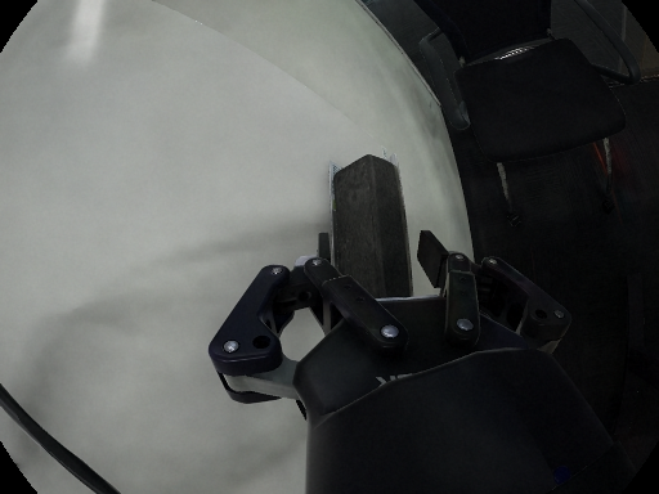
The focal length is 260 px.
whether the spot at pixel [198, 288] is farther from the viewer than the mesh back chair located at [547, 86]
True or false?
false
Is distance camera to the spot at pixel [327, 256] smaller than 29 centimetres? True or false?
true
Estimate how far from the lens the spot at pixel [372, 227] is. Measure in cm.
~18.8 centimetres
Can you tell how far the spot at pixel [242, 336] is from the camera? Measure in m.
~0.079 metres
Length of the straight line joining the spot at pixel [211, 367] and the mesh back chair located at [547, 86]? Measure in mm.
~963 millimetres
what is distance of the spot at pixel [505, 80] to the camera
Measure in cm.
~58.0 centimetres
